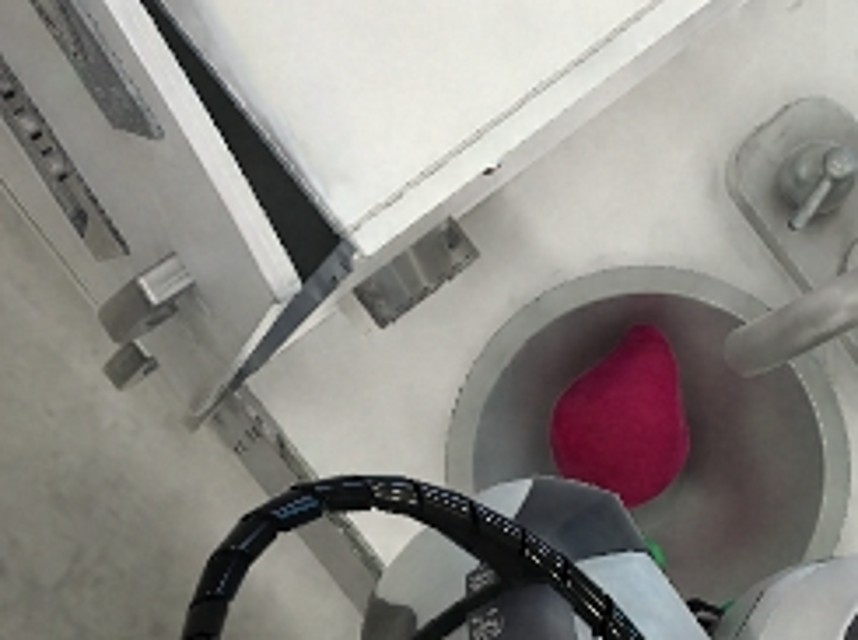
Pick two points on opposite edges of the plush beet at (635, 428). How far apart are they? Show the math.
Real size: about 5.8 cm
Edges: (581, 374), (679, 471)
Size in pixels = sqrt((679 - 581)^2 + (471 - 374)^2) = 138 px
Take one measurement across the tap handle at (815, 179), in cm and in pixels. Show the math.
Real size: about 2.8 cm
Edges: (795, 149), (833, 207)
Size in pixels = sqrt((833 - 795)^2 + (207 - 149)^2) = 69 px
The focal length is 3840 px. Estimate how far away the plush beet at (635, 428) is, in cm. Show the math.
Depth = focal length * real size / size in pixels = 3840 * 5.8 / 138 = 161.4 cm
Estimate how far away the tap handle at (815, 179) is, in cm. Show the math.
Depth = focal length * real size / size in pixels = 3840 * 2.8 / 69 = 155.8 cm
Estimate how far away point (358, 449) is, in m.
1.533
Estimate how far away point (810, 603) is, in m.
1.218
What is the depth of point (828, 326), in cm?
141.0
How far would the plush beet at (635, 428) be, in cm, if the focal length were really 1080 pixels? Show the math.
Depth = focal length * real size / size in pixels = 1080 * 5.8 / 138 = 45.4 cm
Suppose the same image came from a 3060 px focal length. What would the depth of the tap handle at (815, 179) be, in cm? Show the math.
Depth = focal length * real size / size in pixels = 3060 * 2.8 / 69 = 124.2 cm
